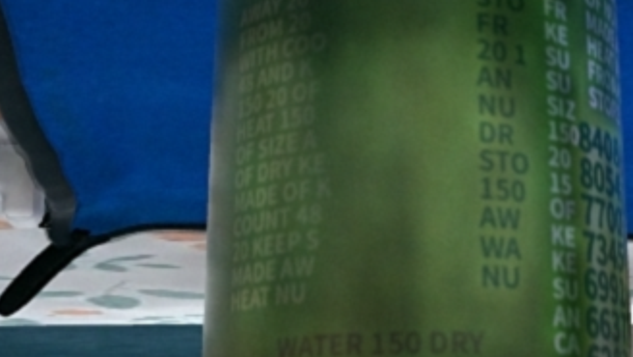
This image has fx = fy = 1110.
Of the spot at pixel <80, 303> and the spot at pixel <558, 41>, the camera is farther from the spot at pixel <80, 303>.
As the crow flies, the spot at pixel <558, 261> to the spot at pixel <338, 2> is 0.04 metres.
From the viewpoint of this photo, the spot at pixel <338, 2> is 0.13 metres away.
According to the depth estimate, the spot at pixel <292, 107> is 0.13 metres from the camera.
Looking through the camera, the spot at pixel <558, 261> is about 0.13 metres away.
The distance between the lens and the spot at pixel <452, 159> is 0.13 metres.
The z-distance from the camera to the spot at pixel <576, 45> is 0.14 metres.
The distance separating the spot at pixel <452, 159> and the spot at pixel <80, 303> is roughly 0.49 metres.
